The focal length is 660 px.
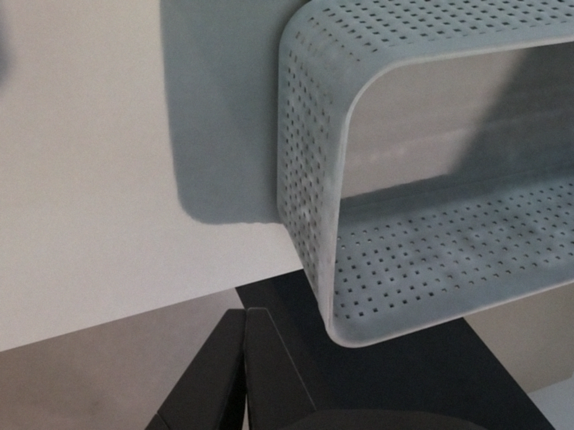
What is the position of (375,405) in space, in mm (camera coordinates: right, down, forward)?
(68, 147, 512)

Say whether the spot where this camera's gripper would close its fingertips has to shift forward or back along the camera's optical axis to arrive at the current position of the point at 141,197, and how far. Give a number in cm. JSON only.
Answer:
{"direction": "forward", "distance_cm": 7.8}

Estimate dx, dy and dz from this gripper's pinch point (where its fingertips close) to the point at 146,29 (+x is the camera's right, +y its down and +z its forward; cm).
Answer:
(-3.2, -7.7, 4.7)

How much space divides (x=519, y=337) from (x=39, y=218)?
179.3cm

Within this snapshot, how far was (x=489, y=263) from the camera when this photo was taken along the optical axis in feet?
0.784

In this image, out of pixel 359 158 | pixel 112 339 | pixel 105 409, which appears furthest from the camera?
pixel 105 409

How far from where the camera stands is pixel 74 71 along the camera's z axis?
0.622 ft

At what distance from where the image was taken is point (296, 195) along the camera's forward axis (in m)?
0.212

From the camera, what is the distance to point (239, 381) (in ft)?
0.414

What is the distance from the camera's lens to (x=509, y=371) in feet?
6.250

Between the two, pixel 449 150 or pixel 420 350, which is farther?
pixel 420 350

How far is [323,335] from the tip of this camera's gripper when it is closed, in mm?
435

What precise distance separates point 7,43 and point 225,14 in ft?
0.201

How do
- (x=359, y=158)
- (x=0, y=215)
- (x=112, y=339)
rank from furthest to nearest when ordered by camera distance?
(x=112, y=339)
(x=359, y=158)
(x=0, y=215)

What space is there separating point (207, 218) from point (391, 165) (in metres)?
0.072

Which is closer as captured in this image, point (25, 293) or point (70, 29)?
point (70, 29)

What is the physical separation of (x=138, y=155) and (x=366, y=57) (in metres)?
0.087

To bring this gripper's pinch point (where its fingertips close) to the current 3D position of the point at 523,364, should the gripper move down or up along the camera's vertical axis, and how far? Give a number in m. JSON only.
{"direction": "down", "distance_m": 0.405}

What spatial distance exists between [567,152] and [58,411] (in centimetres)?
128.0

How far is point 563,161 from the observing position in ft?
0.934

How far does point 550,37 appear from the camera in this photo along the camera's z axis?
0.548 ft

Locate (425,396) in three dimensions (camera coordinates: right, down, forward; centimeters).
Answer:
(10.8, 14.1, 51.7)

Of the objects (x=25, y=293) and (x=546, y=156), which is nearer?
(x=25, y=293)

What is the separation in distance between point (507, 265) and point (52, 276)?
0.160 metres

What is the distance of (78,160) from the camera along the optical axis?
0.206m

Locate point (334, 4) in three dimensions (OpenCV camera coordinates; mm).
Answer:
(14, -62, 195)

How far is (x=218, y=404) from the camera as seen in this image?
0.112 metres
